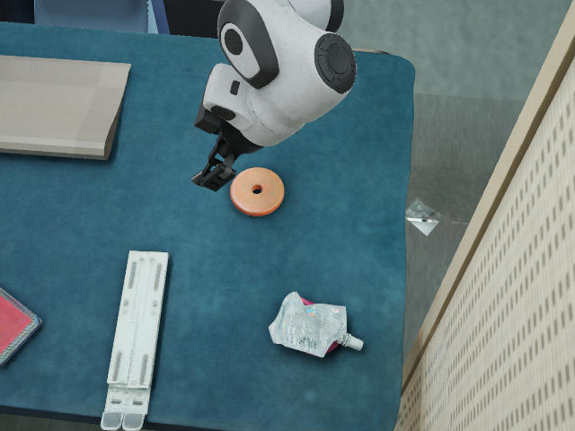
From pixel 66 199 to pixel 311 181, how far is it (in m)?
0.41

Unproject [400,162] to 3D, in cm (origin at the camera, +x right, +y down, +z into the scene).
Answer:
(18.9, -9.0, 128.5)

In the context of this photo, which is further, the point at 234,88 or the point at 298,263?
the point at 298,263

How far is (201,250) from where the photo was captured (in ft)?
3.97

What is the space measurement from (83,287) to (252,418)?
0.33m

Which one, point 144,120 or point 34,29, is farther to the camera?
point 34,29

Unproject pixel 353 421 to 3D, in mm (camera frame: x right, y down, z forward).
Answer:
(93, 291, 1081)

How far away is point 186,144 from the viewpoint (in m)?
1.30

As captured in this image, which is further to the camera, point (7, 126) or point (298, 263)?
point (7, 126)

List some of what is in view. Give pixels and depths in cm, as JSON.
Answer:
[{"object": "orange ring toy", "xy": [249, 200], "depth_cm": 123.5}, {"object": "long white slotted bar", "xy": [150, 268], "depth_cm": 117.7}, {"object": "beige rectangular slab", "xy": [5, 118], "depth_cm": 129.5}]

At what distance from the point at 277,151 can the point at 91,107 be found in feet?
1.09

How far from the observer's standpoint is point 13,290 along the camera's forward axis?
1.18 metres

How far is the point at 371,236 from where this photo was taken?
4.000ft

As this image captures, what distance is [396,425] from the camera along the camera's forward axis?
4.857ft

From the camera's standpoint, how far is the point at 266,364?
1122 millimetres

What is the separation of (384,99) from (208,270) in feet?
1.44

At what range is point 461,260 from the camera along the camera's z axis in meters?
0.89

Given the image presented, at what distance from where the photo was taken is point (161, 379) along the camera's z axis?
1.11m
